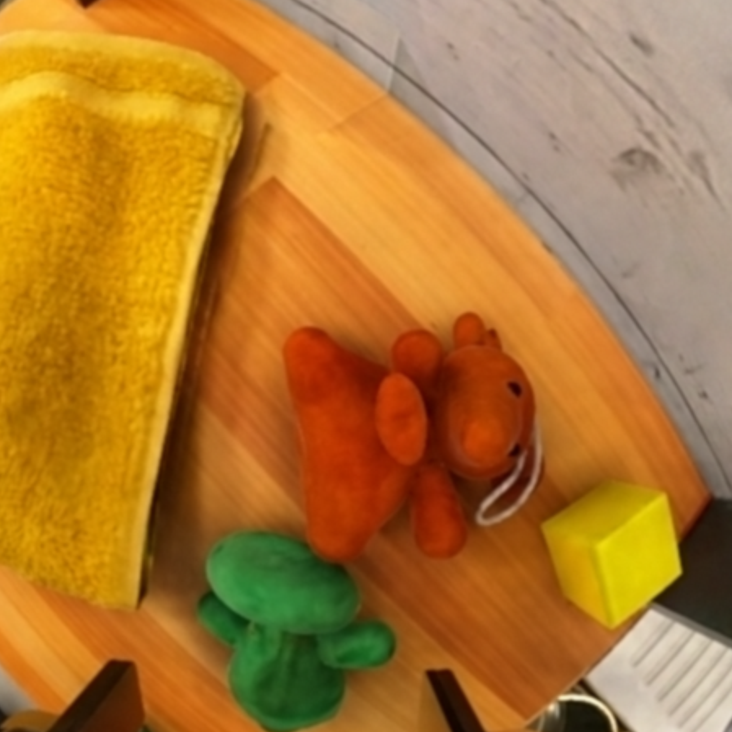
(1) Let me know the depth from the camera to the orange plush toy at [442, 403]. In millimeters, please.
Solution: about 100 mm
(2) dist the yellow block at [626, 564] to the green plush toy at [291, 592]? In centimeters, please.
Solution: about 8.9 cm
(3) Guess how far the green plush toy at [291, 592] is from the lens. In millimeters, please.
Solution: about 90 mm
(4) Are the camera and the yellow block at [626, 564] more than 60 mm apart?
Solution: yep
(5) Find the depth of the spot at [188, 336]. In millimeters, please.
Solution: about 117 mm
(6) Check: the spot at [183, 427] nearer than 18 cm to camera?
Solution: yep
